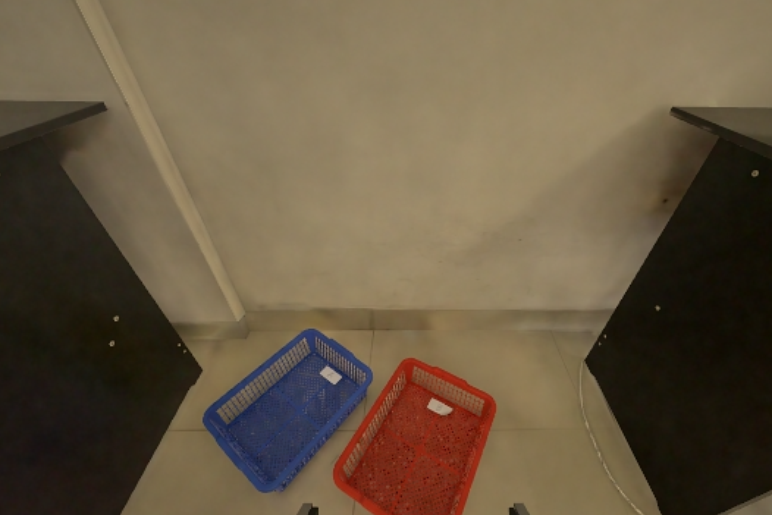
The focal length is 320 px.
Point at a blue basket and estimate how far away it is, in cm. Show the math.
Position in the image: (210, 420)
Edge pixels: (254, 369), (326, 441)
Apparent size = √((326 − 254)² + (441 − 369)²) = 102 px
True size ≈ 26.6 cm
Depth = focal length × true size ÷ apparent size = 320 × 26.6 ÷ 102 = 83.5 cm
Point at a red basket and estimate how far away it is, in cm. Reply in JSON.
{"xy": [404, 367], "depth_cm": 88.4}
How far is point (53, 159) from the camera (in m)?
0.548
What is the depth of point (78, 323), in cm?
59.0
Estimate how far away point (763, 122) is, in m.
0.560
